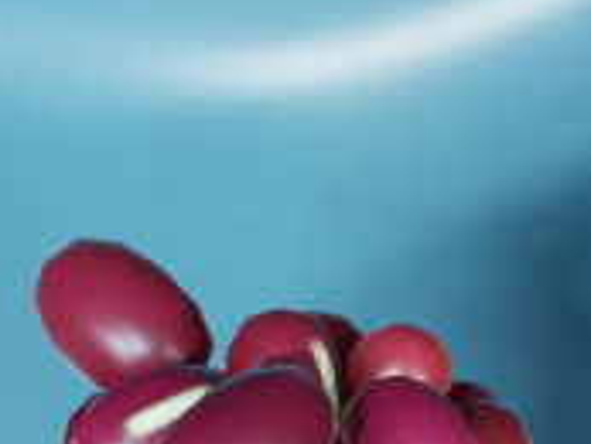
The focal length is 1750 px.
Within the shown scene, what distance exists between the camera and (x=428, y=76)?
0.637 feet

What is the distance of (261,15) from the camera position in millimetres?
195

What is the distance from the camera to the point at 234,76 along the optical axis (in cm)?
19.6

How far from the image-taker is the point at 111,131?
0.194 meters

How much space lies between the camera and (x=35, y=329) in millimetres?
182

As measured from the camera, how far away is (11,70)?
0.630ft

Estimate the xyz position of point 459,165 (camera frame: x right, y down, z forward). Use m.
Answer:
(0.018, -0.006, 0.190)

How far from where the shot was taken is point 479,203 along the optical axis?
188 millimetres

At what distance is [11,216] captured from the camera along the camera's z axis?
0.187m

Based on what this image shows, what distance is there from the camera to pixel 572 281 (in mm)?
180
